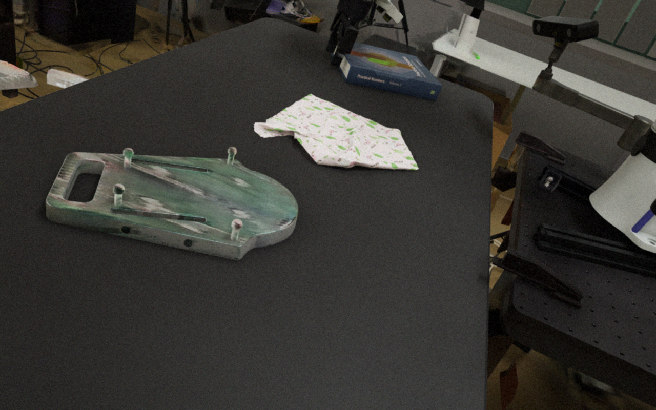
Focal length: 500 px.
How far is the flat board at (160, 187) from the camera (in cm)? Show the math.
Real span ~ 28.0 cm
Edge pixels: (61, 167), (297, 216)
Span in the image = sqrt((297 - 61)**2 + (216 - 167)**2) = 241 px
Depth = focal length * real span / span in the image = 500 * 28.0 / 241 = 58.1 cm
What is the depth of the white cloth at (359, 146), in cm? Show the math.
Real span ~ 27.0 cm
Edge pixels: (277, 113), (416, 170)
Span in the image = sqrt((416 - 277)**2 + (170 - 113)**2) = 150 px
Depth = focal length * real span / span in the image = 500 * 27.0 / 150 = 90.0 cm
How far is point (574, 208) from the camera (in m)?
0.870
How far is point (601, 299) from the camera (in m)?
0.654
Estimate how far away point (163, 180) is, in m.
0.607
